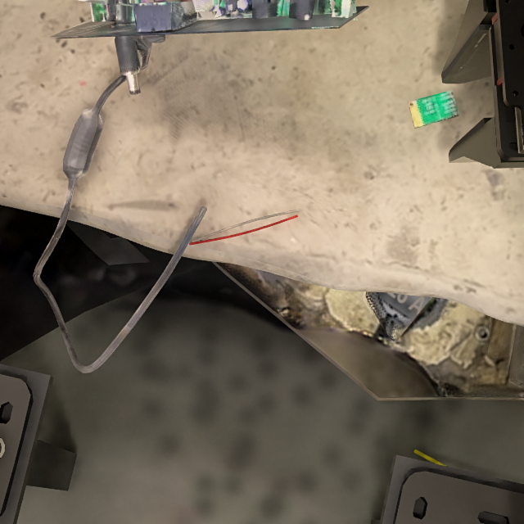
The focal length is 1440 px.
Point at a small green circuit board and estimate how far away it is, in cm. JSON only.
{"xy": [440, 110], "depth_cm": 73.2}
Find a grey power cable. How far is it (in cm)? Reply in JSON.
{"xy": [79, 148], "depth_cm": 70.9}
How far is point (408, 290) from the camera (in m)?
0.72
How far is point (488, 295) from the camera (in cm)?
72.2
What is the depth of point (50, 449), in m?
1.39
